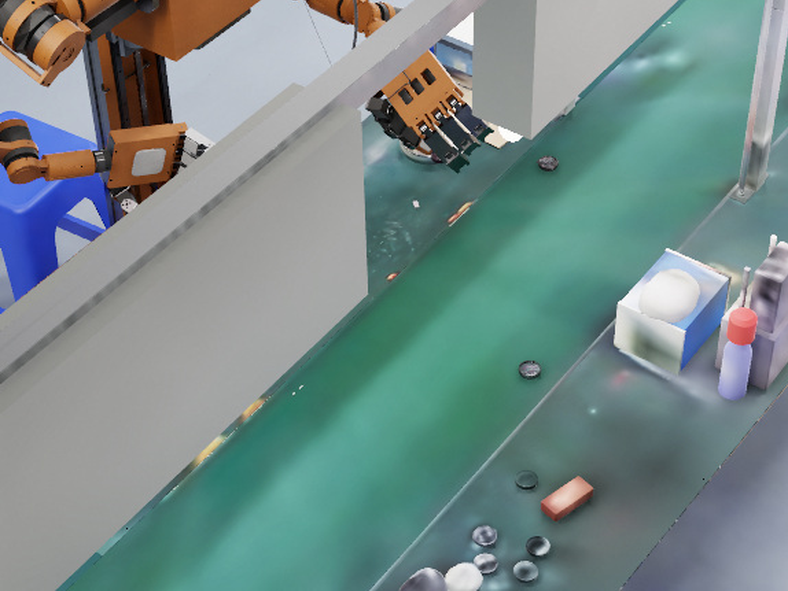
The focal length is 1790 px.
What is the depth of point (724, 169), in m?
3.520
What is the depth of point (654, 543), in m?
2.825
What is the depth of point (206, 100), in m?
4.912
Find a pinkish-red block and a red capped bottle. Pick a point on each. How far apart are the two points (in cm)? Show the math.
Pinkish-red block: at (570, 501), depth ≈ 286.1 cm
Red capped bottle: at (739, 322), depth ≈ 294.1 cm
Offset in the image plane ≈ 40.0 cm
Depth offset = 294.1 − 286.1 = 8.0 cm
Distance = √(offset in the image plane² + depth offset²) = √(40.0² + 8.0²) = 40.8 cm
